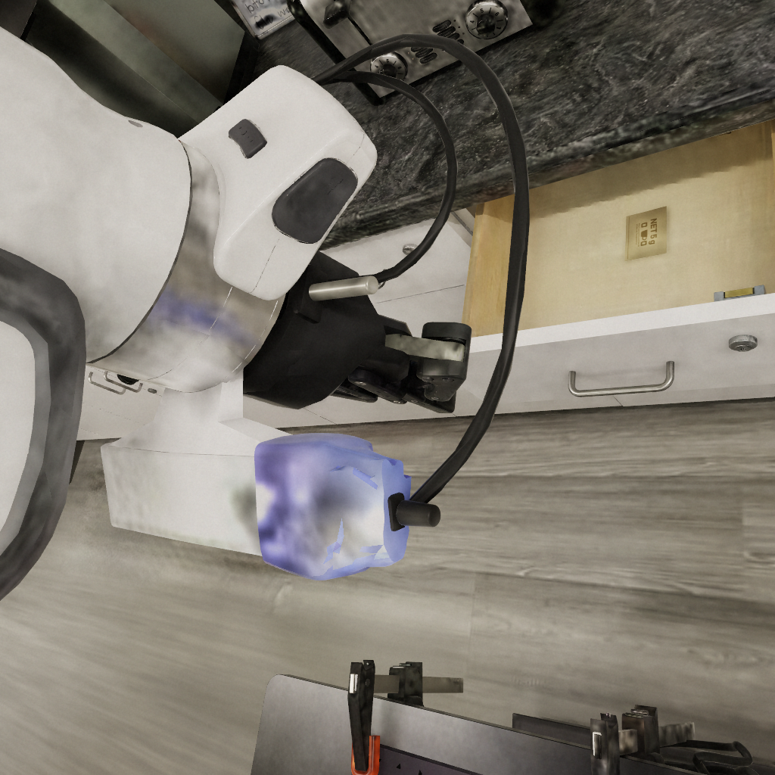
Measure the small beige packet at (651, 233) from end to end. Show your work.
Real span: about 4.6 cm
Endpoints: (625, 233), (666, 233)
Span in pixels = 666 - 625 = 41 px
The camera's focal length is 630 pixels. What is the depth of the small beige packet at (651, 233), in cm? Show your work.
Distance = focal length * real span / span in pixels = 630 * 4.6 / 41 = 70.7 cm
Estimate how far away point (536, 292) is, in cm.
79.6
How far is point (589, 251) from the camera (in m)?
0.77
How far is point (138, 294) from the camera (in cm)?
19.6
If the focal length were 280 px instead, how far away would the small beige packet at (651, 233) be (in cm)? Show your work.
Distance = focal length * real span / span in pixels = 280 * 4.6 / 41 = 31.4 cm
